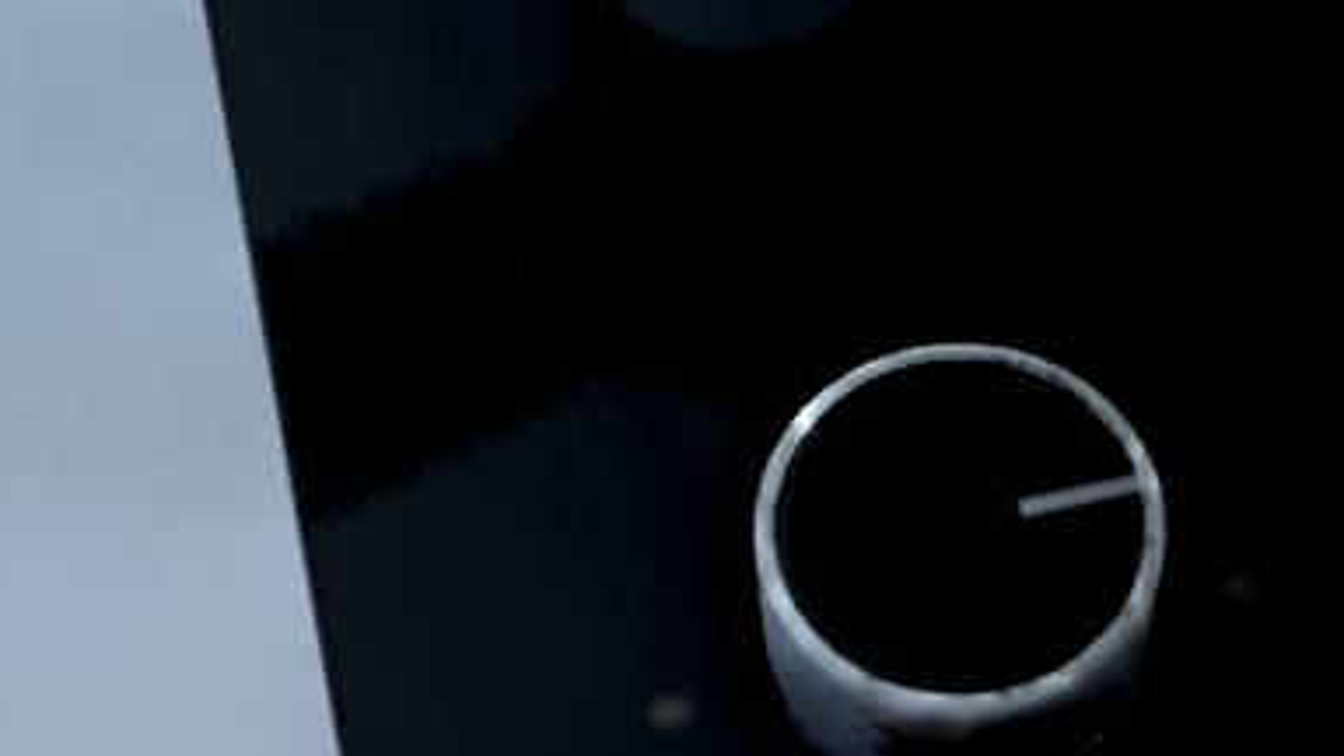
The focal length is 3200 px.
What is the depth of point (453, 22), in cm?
36.1
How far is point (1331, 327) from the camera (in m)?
0.329
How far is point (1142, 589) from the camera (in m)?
0.287
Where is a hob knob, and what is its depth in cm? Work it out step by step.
Location: (981, 509)
Opposite edges: (756, 567), (1162, 567)
Size in the image = 1162 - 756 = 406 px
Real size ≈ 3.6 cm
Distance = focal length · real size / size in the image = 3200 · 3.6 / 406 = 28.4 cm
